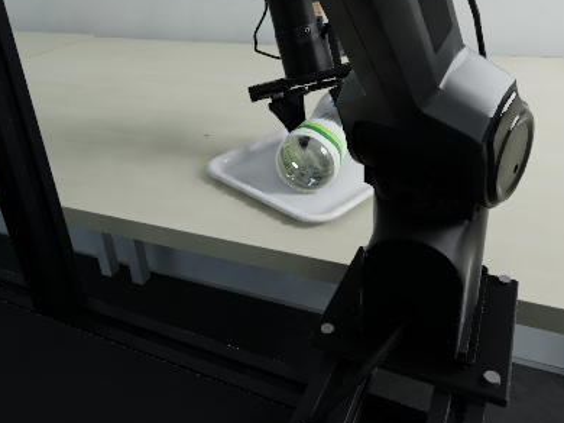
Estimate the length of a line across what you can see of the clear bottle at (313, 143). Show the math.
Real span ≈ 6.1 cm
Opposite edges: (296, 128), (339, 166)
Span in pixels = √((339 - 296)² + (166 - 128)²) = 57 px
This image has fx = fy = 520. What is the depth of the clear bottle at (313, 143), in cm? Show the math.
Depth = focal length · real span / span in pixels = 520 · 6.1 / 57 = 55.6 cm
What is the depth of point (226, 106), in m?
0.831
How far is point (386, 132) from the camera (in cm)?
30.0
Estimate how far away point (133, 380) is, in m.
0.363
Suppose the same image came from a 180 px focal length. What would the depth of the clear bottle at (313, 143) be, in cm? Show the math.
Depth = focal length · real span / span in pixels = 180 · 6.1 / 57 = 19.3 cm
